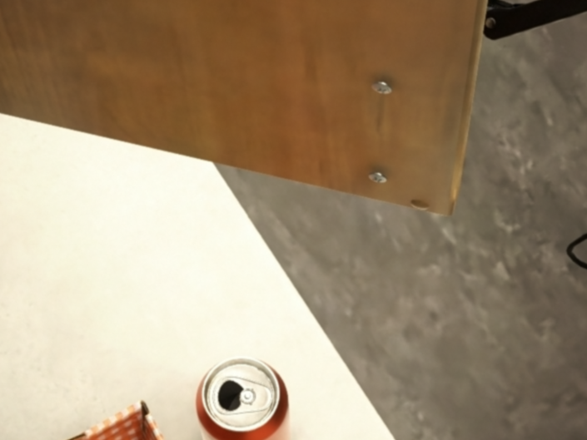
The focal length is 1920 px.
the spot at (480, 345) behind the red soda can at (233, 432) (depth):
105cm
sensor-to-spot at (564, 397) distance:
235cm
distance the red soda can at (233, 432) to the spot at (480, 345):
108cm
